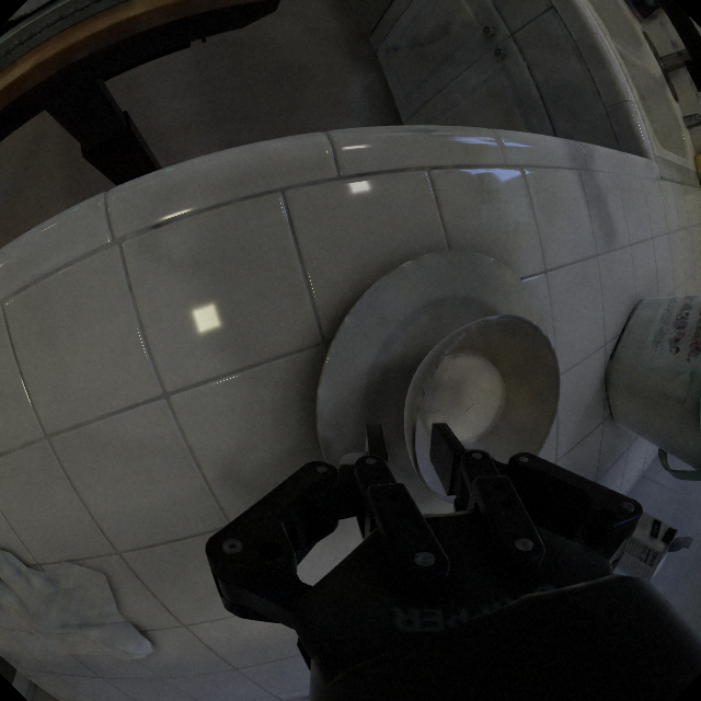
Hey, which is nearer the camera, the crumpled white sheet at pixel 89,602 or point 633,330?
crumpled white sheet at pixel 89,602
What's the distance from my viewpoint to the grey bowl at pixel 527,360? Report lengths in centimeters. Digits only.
21.5
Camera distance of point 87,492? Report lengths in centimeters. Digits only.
17.5
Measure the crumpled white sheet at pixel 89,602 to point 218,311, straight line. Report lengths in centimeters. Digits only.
31.5
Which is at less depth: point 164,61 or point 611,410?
point 611,410
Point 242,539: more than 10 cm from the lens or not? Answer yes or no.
no
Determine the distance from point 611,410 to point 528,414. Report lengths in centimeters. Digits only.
25.5
